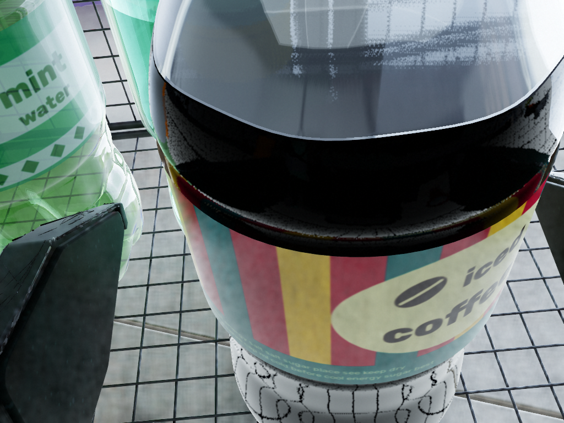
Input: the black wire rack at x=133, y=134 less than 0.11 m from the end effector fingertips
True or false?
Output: false
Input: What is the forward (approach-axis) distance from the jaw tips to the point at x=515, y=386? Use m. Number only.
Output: 0.012
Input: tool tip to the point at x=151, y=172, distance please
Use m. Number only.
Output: 0.161
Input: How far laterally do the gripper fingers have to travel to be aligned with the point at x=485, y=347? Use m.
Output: right by 0.060
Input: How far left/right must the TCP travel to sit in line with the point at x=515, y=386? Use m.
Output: right by 0.062
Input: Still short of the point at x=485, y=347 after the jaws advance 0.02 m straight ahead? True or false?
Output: true
